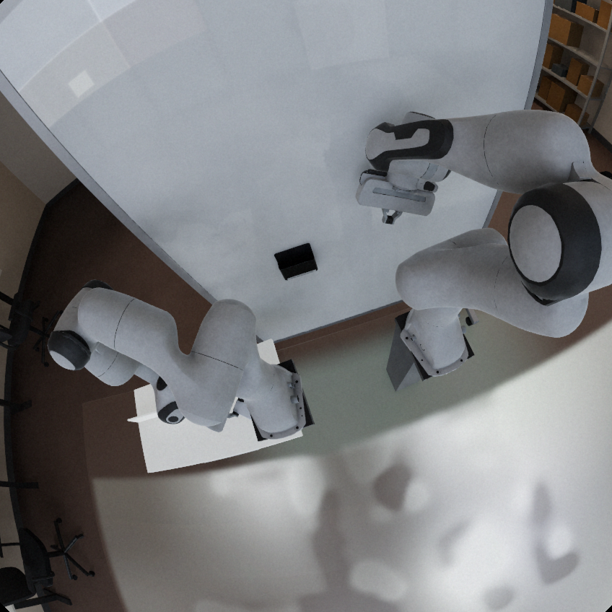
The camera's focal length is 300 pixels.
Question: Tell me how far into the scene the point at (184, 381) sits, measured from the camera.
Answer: 0.473 m.

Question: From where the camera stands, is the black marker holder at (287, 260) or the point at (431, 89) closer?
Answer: The point at (431, 89).

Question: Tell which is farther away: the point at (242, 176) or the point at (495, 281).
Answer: The point at (242, 176).

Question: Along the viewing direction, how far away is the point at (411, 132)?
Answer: 0.375 m.

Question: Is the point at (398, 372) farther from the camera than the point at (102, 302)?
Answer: Yep.

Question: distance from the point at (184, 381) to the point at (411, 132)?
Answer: 0.550 m.

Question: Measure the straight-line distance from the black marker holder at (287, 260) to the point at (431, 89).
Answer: 0.702 m.

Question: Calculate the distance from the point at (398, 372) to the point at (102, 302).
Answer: 1.150 m.

